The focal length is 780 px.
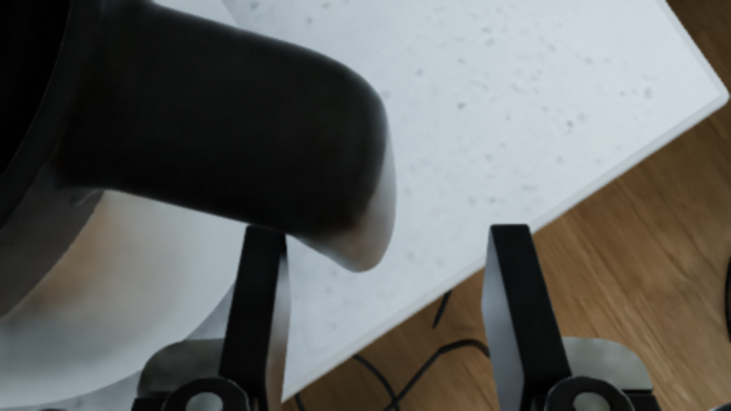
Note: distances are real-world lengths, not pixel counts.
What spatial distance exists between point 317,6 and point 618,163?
12.4cm

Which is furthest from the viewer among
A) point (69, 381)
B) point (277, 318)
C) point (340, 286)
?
point (340, 286)

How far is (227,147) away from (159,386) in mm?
36

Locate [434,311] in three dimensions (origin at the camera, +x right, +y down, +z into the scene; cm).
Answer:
(10.5, 16.2, 118.4)

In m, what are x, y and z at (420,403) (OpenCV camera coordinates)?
(0.082, 0.296, 1.167)

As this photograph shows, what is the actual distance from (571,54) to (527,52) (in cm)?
1.7

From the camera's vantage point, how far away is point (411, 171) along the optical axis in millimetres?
279

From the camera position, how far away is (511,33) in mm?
287

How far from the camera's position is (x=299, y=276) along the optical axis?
0.892 feet

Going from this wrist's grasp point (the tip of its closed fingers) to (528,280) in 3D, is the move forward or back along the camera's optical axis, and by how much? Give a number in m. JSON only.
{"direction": "back", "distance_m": 0.021}

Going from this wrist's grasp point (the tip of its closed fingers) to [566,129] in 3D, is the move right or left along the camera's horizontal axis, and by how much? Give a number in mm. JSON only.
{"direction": "right", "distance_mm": 69}

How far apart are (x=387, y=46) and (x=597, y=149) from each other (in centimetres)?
8.5

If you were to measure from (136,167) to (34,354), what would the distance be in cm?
7.2

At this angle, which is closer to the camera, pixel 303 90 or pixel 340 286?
pixel 303 90

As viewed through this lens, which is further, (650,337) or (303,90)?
(650,337)

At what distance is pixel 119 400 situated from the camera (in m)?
0.263

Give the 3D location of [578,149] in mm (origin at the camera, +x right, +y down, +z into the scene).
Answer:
(78, -21, 284)

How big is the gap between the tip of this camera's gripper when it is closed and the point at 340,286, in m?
0.126

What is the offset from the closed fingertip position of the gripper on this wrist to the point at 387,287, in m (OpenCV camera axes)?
(0.004, 0.018, 0.125)

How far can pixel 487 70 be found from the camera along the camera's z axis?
0.285 meters

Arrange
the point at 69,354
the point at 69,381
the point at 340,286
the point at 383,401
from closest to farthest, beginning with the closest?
the point at 69,354 < the point at 69,381 < the point at 340,286 < the point at 383,401

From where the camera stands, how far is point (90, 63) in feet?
0.331

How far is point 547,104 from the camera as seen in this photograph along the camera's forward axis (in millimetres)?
285

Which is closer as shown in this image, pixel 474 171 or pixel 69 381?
pixel 69 381

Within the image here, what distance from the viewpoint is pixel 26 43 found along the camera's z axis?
0.410 feet

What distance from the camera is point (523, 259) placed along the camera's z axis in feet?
0.432

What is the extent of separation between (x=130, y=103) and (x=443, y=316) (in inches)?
43.47
